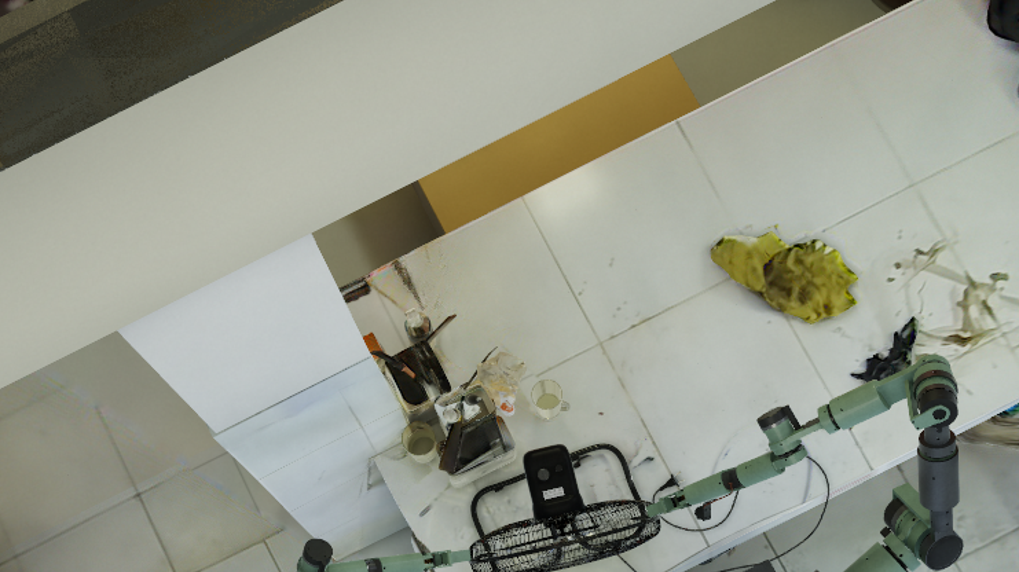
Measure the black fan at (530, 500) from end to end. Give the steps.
Real size ≈ 36.6 cm
Edges: (471, 514), (631, 477)
Size in pixels = √((631 − 471)² + (514 − 477)²) = 164 px
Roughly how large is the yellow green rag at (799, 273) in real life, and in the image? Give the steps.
Real size ≈ 30.2 cm
Edges: (739, 235), (851, 307)
Size in pixels = √((851 − 739)² + (307 − 235)²) = 133 px
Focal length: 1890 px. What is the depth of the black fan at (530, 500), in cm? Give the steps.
Distance = focal length × real size / size in pixels = 1890 × 36.6 / 164 = 421.8 cm
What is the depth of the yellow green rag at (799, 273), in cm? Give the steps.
Distance = focal length × real size / size in pixels = 1890 × 30.2 / 133 = 429.2 cm
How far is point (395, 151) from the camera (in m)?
2.71
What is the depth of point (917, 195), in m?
4.31
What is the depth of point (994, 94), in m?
4.34
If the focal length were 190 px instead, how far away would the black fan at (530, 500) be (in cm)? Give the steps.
Distance = focal length × real size / size in pixels = 190 × 36.6 / 164 = 42.4 cm
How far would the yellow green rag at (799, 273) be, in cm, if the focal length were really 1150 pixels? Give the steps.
Distance = focal length × real size / size in pixels = 1150 × 30.2 / 133 = 261.1 cm
